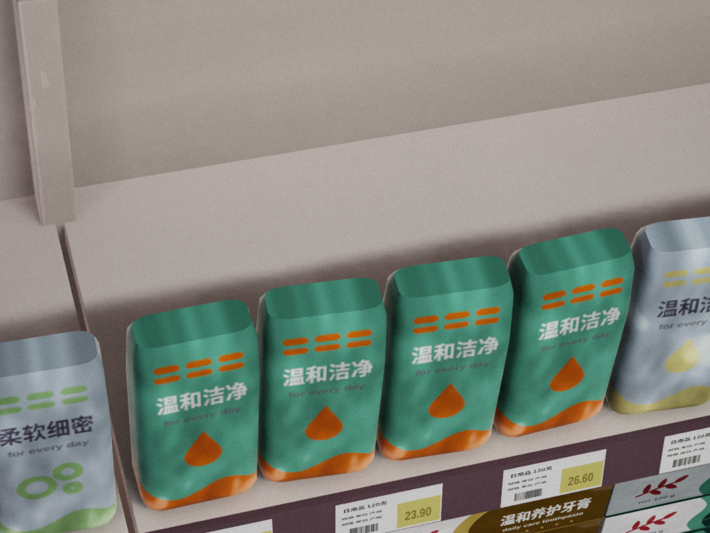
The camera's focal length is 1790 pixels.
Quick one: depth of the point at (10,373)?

4.0 ft

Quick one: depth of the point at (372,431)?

4.5 ft

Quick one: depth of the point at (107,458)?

4.3 ft

